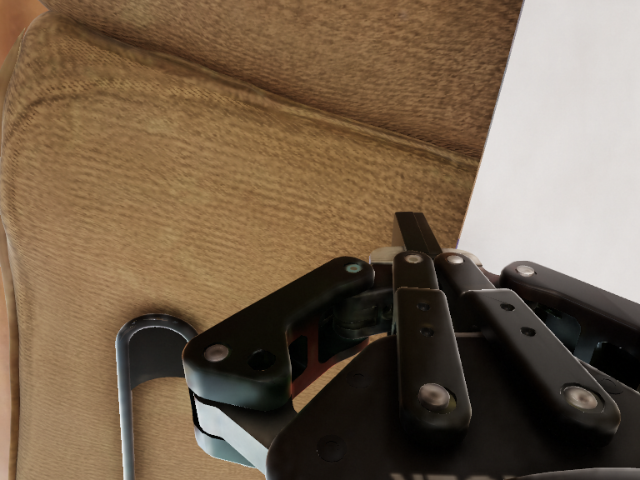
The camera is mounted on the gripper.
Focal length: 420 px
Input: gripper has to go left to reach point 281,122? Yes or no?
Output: yes
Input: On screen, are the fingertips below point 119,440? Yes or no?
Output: no
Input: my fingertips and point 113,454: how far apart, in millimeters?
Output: 252 millimeters
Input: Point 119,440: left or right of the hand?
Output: left
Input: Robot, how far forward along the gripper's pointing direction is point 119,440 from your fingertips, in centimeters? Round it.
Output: 3 centimeters
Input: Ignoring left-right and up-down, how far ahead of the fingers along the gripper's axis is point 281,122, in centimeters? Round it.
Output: 4 centimeters
